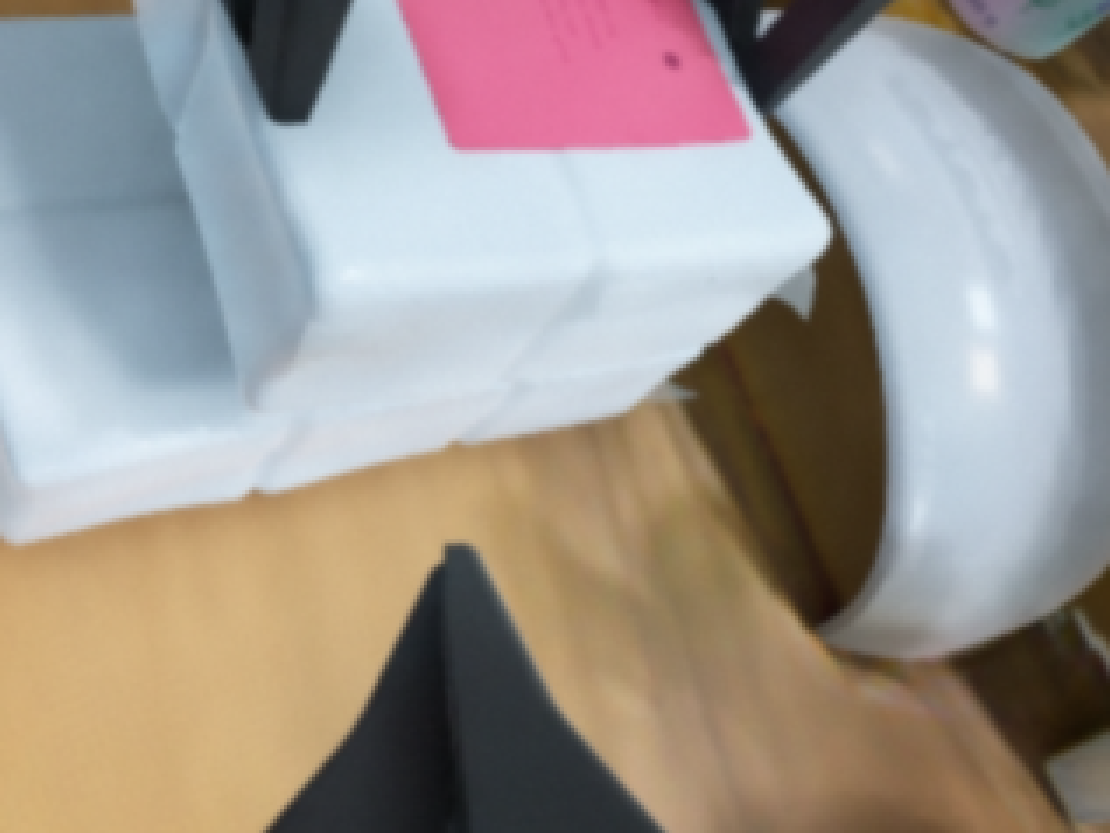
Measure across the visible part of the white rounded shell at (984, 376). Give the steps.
Physical size ≈ 14.8 cm
Edges: (957, 35), (1005, 633)
Apparent size = √((1005 - 957)² + (633 - 35)²) = 600 px
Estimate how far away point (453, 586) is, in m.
0.097
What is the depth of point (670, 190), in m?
0.163
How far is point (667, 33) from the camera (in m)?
0.179
